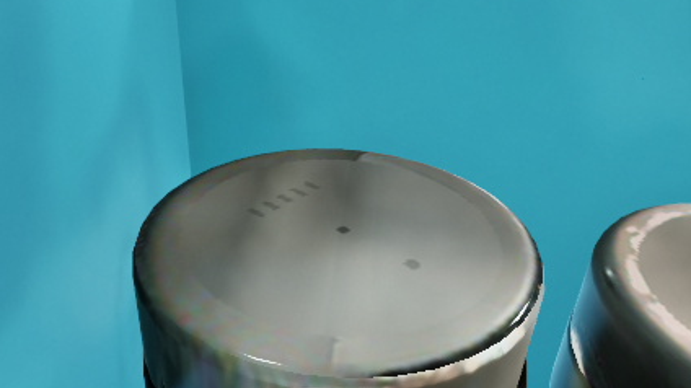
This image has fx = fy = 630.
Give me the depth of the spot at pixel <147, 209>. (Unit: centimeters)
20.6
Which one is less deep in the scene, the spot at pixel <473, 113> or the spot at pixel <101, 154>?
spot at pixel <101, 154>
What is the distance between the camera and the spot at pixel <455, 212> in centimeters?
19.3
Give me the depth of the spot at pixel <375, 299>. (Unit: centimeters)
15.3
